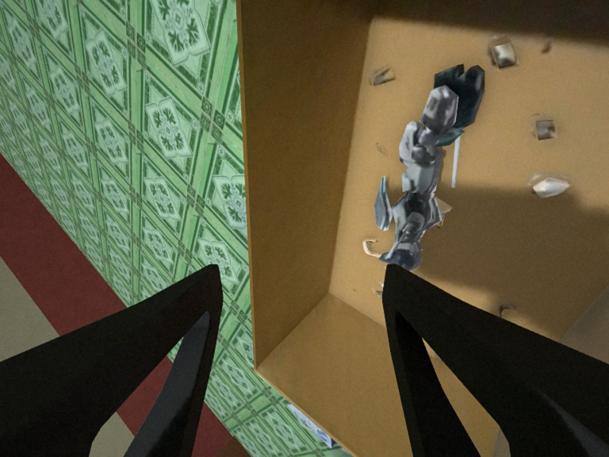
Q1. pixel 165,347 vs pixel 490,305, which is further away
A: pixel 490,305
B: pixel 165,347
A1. A

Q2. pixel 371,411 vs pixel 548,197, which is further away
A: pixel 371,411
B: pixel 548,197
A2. A

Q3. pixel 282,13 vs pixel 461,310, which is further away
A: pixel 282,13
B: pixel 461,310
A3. A

